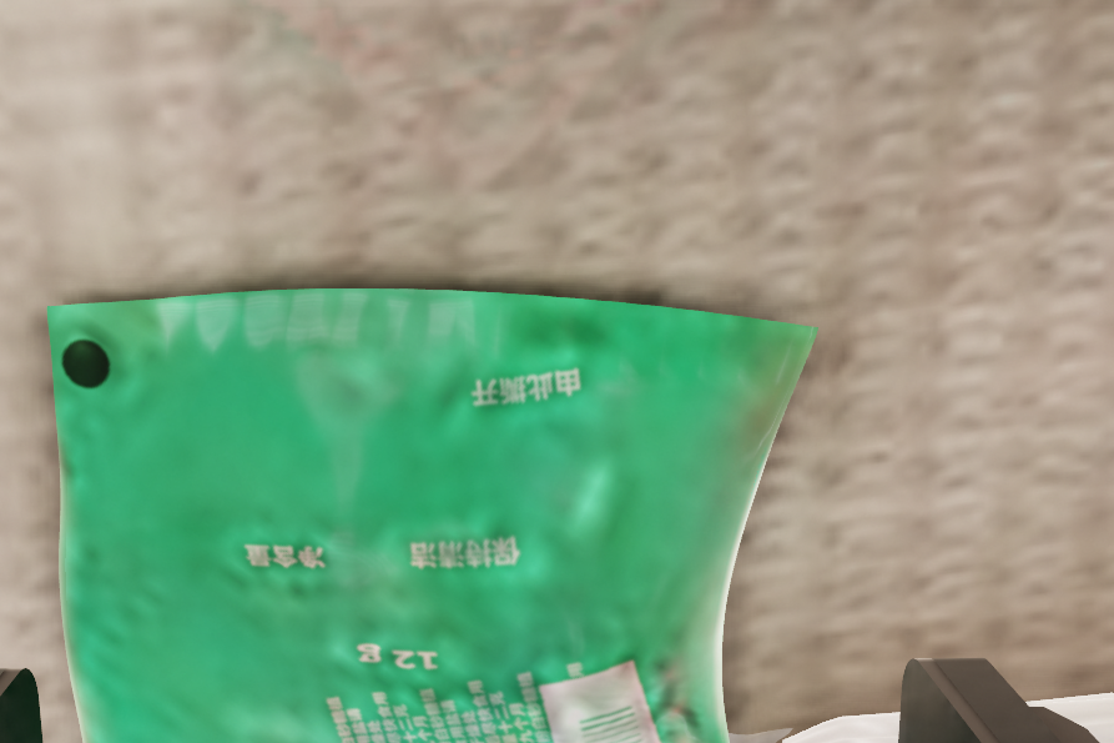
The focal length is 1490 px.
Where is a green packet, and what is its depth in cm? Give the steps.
Pixel: (354, 632)
Opposite edges: (62, 623), (723, 623)
Size in the image = 723 - 62 = 661 px
Physical size ≈ 7.9 cm
Depth = focal length · physical size / size in the image = 1490 · 7.9 / 661 = 17.8 cm
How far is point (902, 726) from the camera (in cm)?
14.7
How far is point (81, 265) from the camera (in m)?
0.17
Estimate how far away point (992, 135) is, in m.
0.17
